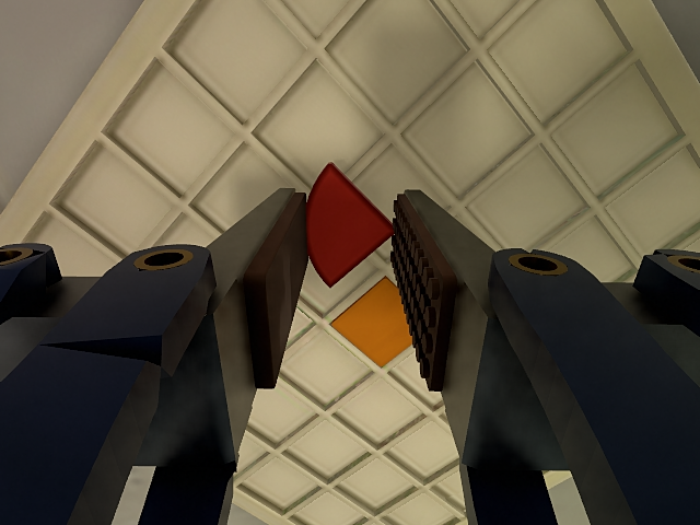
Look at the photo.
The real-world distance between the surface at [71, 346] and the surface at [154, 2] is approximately ten centimetres.
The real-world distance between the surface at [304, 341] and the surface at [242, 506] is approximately nine centimetres.
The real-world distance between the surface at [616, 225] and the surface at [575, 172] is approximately two centimetres.
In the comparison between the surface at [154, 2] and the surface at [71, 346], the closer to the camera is the surface at [71, 346].
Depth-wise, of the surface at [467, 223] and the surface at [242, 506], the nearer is the surface at [467, 223].
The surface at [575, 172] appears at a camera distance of eleven centimetres.
